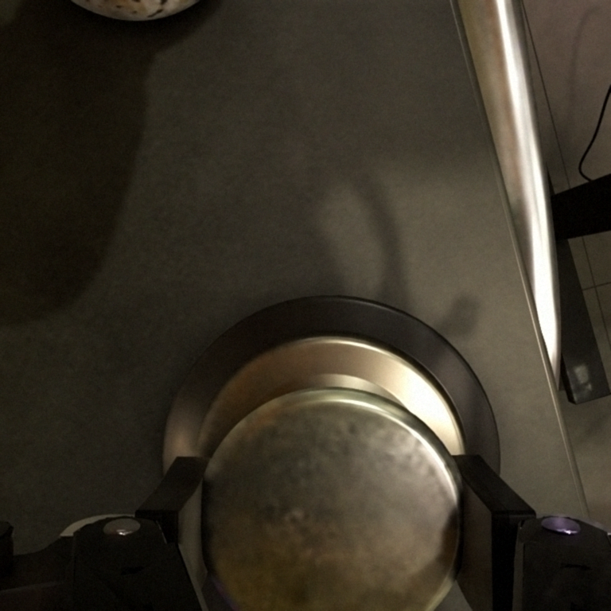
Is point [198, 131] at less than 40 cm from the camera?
Yes.
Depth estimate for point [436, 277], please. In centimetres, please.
Approximately 17.3 cm.
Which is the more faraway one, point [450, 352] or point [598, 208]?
Point [598, 208].
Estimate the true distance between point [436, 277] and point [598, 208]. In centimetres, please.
Approximately 66.4 cm.
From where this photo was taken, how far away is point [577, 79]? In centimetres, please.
Approximately 102.9 cm.
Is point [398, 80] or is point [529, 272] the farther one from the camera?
Point [529, 272].
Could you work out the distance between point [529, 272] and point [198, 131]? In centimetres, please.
Approximately 15.2 cm.
